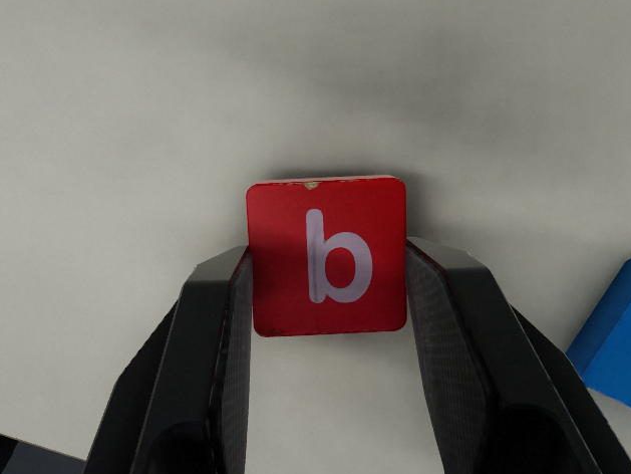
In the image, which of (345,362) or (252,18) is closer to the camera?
(252,18)

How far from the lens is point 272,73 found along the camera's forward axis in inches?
4.30

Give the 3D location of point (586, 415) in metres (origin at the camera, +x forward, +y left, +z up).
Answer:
(0.063, -0.033, -0.022)

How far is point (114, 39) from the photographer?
4.21 inches

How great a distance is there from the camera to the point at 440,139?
114mm

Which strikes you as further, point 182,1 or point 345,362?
point 345,362

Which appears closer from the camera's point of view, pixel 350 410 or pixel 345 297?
pixel 345 297

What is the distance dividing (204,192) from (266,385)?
0.05 meters

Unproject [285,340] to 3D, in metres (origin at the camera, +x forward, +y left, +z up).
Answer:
(0.125, 0.007, -0.026)

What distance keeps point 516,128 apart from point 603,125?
2.0 centimetres

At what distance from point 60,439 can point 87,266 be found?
0.05 m

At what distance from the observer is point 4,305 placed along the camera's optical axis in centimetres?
12.1

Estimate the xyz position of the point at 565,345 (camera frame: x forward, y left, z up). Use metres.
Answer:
(0.127, -0.063, -0.027)

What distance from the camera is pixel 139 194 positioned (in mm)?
115

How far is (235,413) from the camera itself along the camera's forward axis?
0.231 ft

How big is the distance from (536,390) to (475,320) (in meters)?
0.01

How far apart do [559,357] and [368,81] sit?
0.07 metres

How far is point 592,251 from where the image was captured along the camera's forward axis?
12.1 centimetres

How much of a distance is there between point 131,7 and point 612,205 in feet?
0.38

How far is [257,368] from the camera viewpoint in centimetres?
12.7

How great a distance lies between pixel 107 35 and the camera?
107 mm
